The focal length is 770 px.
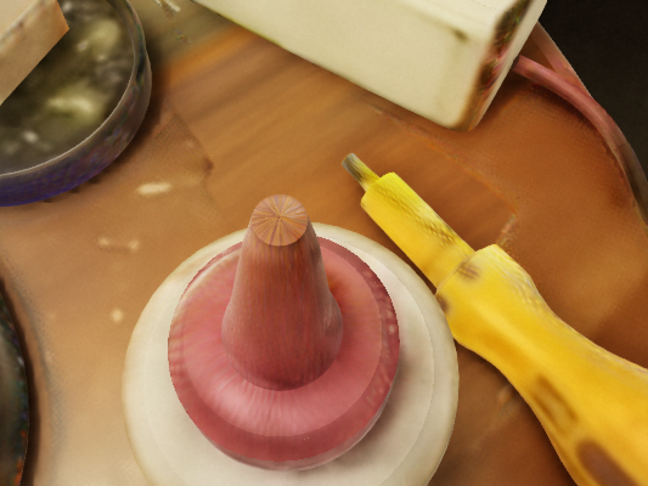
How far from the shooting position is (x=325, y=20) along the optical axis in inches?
7.44

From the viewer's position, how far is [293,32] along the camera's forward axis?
0.199 m

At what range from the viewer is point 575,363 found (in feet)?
0.504

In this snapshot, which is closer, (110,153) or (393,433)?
(393,433)

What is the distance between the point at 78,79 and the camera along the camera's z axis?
192mm

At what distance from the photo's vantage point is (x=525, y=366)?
6.20 inches

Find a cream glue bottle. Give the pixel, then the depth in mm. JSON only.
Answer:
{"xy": [417, 414], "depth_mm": 90}

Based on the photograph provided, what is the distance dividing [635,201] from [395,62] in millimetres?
69

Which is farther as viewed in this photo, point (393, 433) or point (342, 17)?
point (342, 17)

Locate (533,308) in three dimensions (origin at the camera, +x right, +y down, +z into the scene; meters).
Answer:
(0.044, 0.014, 0.160)

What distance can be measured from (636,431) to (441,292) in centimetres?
4.6

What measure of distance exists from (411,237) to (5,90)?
0.099 metres

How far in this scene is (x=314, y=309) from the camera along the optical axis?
0.197ft

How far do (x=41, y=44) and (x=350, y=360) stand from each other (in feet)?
0.453

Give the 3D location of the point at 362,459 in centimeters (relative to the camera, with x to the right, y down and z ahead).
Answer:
(0.4, 2.5, 8.7)

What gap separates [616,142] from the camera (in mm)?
192

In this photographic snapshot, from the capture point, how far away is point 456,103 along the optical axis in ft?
0.618

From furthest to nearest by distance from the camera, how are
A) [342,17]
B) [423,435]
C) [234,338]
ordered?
[342,17] > [423,435] > [234,338]
